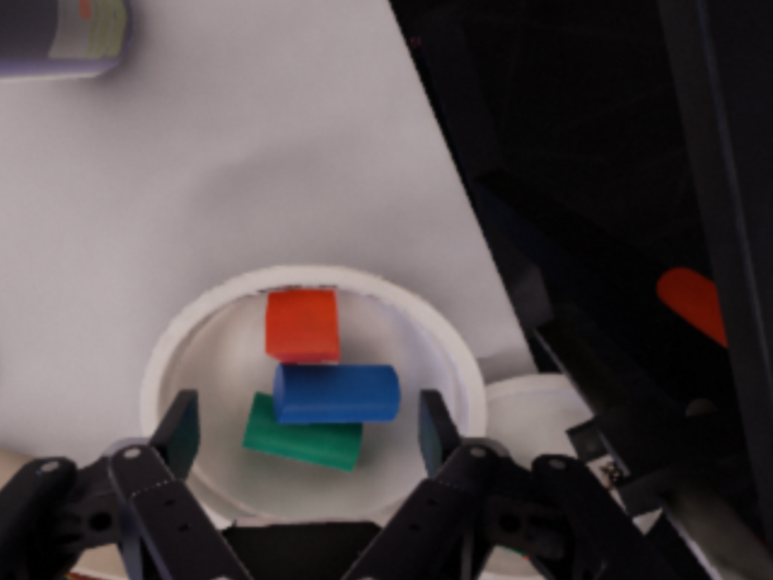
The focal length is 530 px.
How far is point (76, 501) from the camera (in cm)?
12.9
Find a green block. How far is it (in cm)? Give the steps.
Position in the image: (305, 443)
Edges: (248, 419), (359, 446)
Apparent size = √((359 - 248)² + (446 - 419)²) = 114 px
True size ≈ 5.8 cm
Distance = focal length · true size / apparent size = 530 · 5.8 / 114 = 27.0 cm
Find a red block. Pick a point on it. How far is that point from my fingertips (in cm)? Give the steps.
Where the fingertips would meet: at (311, 406), depth ≈ 19.3 cm
Red block: at (291, 317), depth ≈ 21.5 cm
Ahead = object depth - fingertip depth = 21.5 - 19.3 = 2.2 cm
Right of the fingertips ≈ -0.9 cm
Down from the fingertips ≈ -3.0 cm
Total distance = √(ahead² + right² + down²) = √(2.2² + (-0.9)² + (-3.0)²) = 3.8 cm
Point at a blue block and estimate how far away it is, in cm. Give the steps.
Position in the image: (382, 399)
Edges: (272, 392), (400, 392)
Apparent size = 400 - 272 = 128 px
True size ≈ 6.3 cm
Distance = focal length · true size / apparent size = 530 · 6.3 / 128 = 26.1 cm
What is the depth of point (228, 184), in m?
0.260
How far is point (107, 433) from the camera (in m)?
0.316
